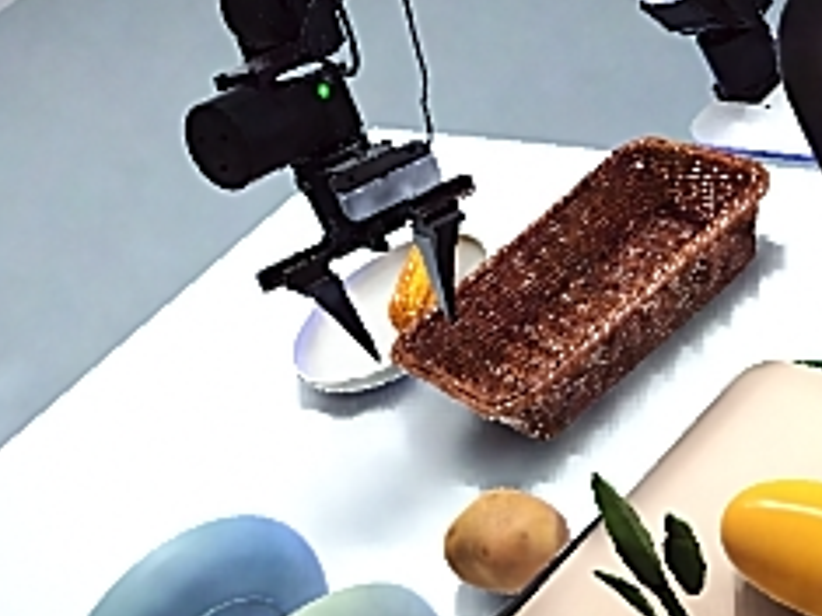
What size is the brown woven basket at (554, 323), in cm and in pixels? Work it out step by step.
Real span ≈ 28.5 cm
Edges: (457, 402), (741, 157)
Span in pixels = √((741 - 457)² + (402 - 157)²) = 375 px
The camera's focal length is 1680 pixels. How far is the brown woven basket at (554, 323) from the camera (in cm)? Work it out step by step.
Distance = focal length × real span / span in pixels = 1680 × 28.5 / 375 = 127.7 cm
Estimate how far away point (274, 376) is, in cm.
148.3
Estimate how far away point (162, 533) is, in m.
1.364
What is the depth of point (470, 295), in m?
1.316
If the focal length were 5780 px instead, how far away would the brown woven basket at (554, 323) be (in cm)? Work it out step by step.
Distance = focal length × real span / span in pixels = 5780 × 28.5 / 375 = 439.3 cm
